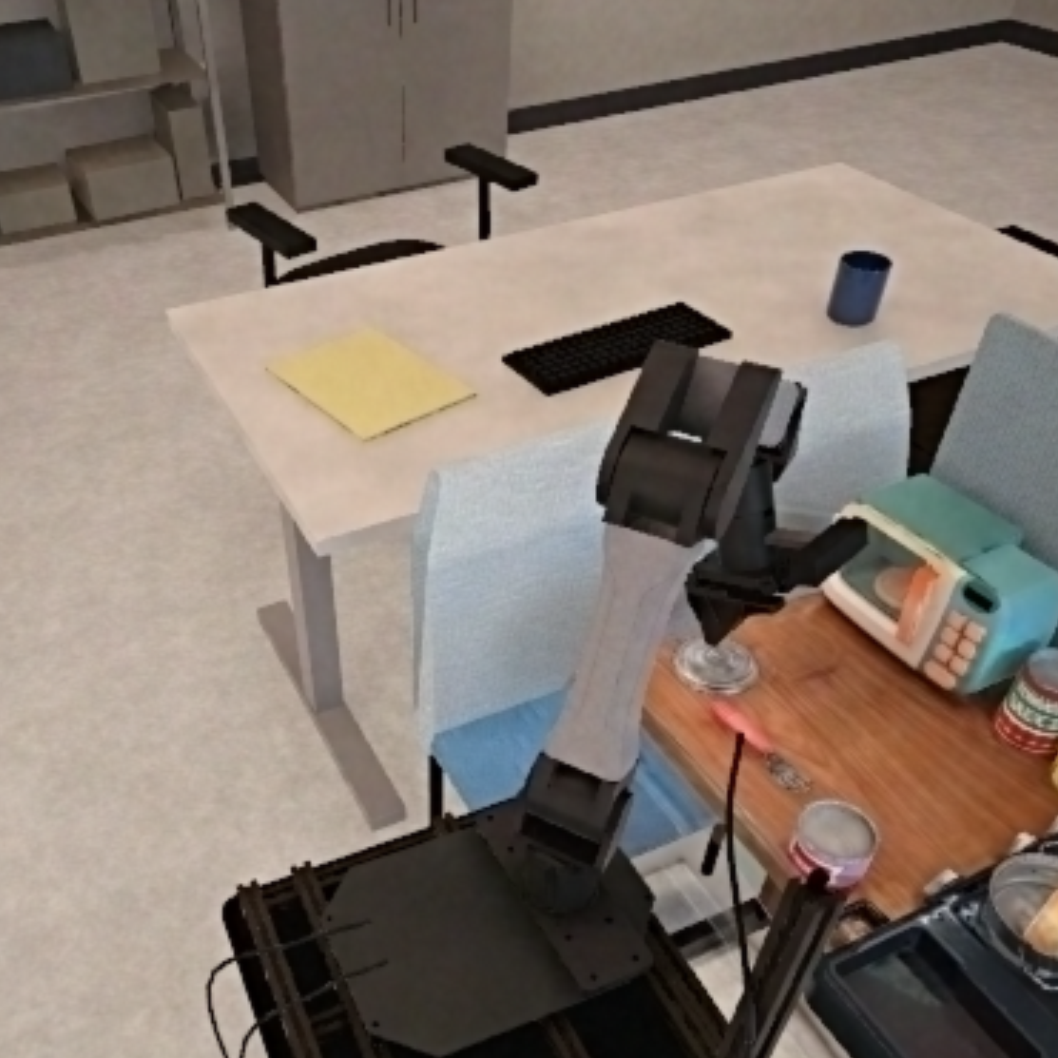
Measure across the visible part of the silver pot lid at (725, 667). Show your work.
True size ≈ 9.1 cm
Endpoints: (673, 662), (760, 671)
Size in the image = √((760 − 673)² + (671 − 662)²) = 87 px
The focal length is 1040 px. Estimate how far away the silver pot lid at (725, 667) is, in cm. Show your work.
Distance = focal length × true size / size in the image = 1040 × 9.1 / 87 = 108.8 cm
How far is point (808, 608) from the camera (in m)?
1.191
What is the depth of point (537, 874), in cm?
86.8
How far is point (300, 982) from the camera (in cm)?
94.0
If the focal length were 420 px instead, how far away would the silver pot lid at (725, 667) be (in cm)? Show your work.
Distance = focal length × true size / size in the image = 420 × 9.1 / 87 = 43.9 cm
